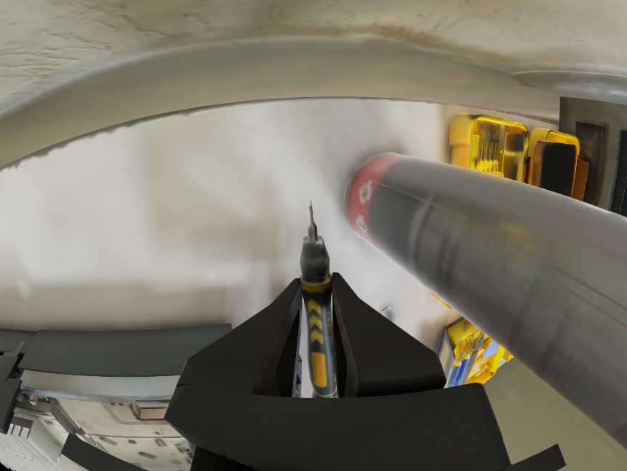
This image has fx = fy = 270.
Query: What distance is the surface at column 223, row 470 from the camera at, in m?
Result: 0.063 m
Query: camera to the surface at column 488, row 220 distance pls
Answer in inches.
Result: 2.6 in
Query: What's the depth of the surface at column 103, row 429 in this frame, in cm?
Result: 9.8 cm
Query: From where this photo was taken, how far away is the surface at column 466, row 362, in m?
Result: 0.239 m
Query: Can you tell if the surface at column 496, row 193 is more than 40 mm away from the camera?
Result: yes
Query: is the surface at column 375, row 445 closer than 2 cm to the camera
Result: no
